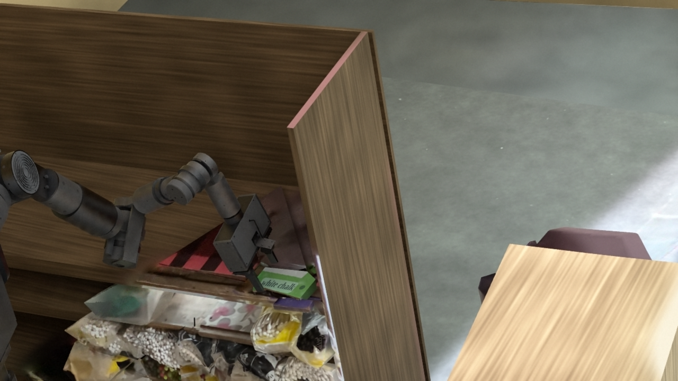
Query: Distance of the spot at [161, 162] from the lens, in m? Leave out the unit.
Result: 3.89
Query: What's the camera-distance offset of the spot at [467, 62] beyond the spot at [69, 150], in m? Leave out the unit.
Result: 1.25
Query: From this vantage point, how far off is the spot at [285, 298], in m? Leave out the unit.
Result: 3.38
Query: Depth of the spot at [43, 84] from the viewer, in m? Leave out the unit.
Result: 3.90
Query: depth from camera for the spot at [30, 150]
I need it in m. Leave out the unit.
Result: 4.05
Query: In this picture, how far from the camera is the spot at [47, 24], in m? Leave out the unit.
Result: 3.78
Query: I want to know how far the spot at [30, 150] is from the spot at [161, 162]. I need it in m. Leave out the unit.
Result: 0.39
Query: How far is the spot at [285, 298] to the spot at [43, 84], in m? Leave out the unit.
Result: 0.93
